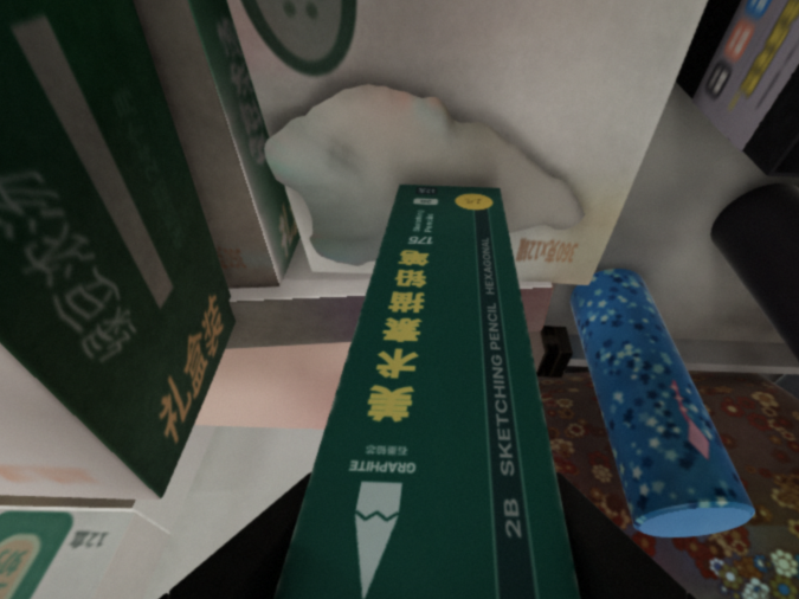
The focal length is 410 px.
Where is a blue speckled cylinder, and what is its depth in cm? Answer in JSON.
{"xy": [630, 364], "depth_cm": 27.8}
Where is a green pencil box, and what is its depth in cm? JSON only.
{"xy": [417, 451], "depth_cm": 8.5}
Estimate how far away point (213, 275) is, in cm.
25.1
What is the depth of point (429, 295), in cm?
12.7
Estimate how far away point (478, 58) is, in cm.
18.2
